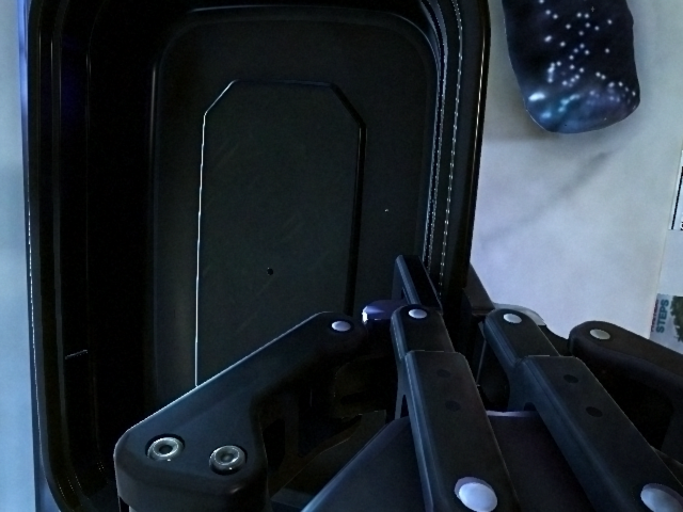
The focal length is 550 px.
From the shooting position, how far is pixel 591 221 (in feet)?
0.921

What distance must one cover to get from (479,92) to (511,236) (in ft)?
0.566

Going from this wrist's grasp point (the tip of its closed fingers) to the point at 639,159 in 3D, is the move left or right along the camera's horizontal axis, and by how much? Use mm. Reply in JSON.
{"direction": "right", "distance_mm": 119}

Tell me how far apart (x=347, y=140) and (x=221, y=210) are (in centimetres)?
5.8

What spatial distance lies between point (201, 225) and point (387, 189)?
3.01 inches

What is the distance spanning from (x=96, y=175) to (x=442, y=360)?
0.156 metres

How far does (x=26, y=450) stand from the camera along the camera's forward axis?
0.371m

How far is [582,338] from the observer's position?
120 mm

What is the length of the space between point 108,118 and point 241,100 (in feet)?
0.162

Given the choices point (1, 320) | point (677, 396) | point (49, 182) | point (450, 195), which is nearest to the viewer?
point (677, 396)

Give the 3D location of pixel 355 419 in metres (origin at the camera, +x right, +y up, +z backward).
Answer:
(0.003, -0.037, -0.126)

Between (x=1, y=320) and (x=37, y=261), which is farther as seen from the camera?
(x=1, y=320)

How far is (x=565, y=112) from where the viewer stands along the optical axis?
24.4cm

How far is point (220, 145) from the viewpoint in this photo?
207 millimetres

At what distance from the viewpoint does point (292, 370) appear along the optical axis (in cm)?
10.4

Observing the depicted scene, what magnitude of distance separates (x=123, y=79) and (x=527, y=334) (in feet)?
0.554

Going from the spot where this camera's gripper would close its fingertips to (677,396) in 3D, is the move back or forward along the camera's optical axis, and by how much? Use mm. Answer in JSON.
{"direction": "back", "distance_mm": 65}

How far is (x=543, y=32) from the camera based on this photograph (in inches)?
9.79

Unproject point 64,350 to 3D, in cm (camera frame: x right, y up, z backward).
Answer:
(-10.3, -3.5, -20.5)

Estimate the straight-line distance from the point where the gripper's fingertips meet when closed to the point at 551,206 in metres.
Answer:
0.144

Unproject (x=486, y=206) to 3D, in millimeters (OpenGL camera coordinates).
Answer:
(78, 27, -298)

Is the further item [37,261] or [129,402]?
[129,402]

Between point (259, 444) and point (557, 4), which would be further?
point (557, 4)

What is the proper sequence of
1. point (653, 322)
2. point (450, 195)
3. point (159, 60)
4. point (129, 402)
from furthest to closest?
point (653, 322) > point (129, 402) > point (159, 60) > point (450, 195)

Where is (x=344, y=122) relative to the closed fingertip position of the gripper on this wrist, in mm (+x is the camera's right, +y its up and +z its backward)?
(-26, 55, -17)

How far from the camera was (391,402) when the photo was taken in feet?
0.414

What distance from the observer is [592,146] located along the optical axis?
27.6 centimetres
